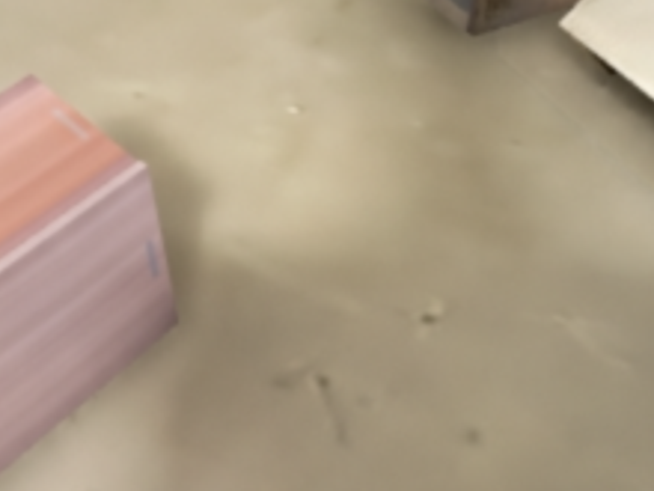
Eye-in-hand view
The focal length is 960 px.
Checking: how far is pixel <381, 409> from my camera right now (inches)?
Estimated at 7.3 in.

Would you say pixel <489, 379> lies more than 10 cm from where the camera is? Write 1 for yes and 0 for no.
1

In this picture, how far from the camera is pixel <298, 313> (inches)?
That's 7.9 in.

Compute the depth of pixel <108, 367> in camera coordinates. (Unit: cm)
The camera is 18.4 cm from pixel <108, 367>.

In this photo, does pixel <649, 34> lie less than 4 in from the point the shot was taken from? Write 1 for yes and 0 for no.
0

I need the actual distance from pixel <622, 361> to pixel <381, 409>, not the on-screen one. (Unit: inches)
About 1.8 in, straight-line.

